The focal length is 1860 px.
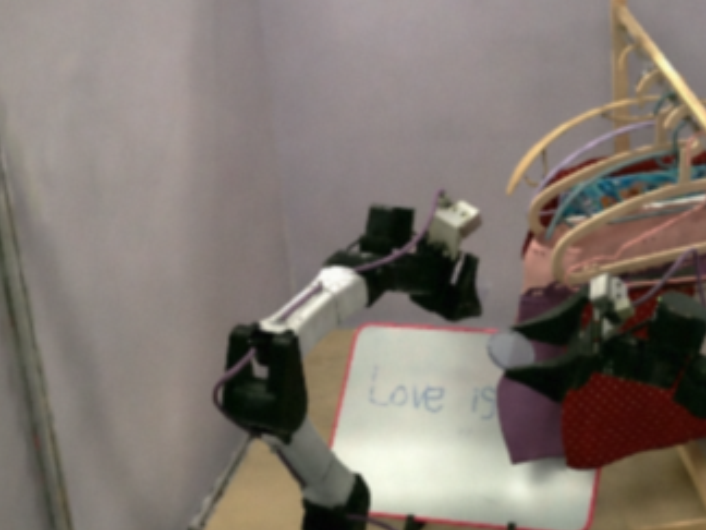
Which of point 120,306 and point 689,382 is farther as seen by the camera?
point 120,306

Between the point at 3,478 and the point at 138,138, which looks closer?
the point at 3,478

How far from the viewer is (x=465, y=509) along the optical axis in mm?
2637

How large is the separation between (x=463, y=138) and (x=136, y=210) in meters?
0.713

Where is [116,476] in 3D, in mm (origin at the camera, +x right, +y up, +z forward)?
(-327, -293, 2570)

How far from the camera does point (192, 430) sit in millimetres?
2852

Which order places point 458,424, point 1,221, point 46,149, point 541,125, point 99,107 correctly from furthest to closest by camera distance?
point 541,125 → point 458,424 → point 99,107 → point 46,149 → point 1,221

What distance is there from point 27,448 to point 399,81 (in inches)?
42.88

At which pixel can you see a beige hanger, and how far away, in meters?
(641,201), 2.540 meters

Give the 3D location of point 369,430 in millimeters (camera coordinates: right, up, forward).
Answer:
(24, -245, 2747)

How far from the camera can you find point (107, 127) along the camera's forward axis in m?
2.518

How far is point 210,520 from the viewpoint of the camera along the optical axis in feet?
9.075

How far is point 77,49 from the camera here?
2418 mm

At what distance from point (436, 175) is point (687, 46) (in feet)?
1.584

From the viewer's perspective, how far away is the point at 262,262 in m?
3.153

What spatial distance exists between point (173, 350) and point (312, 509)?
380 millimetres

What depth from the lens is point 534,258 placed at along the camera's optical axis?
263.9 cm

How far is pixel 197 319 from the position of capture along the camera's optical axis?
112.59 inches
